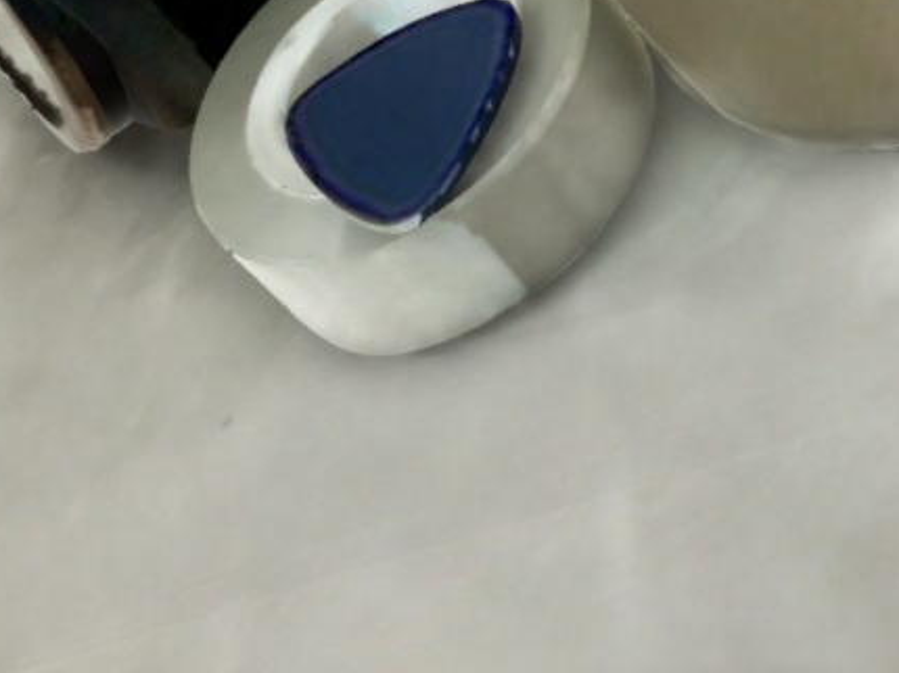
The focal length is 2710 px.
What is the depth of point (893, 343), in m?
0.263
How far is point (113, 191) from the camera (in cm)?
35.0
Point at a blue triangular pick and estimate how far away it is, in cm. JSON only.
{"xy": [360, 126], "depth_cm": 29.7}
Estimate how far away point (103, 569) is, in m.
0.305
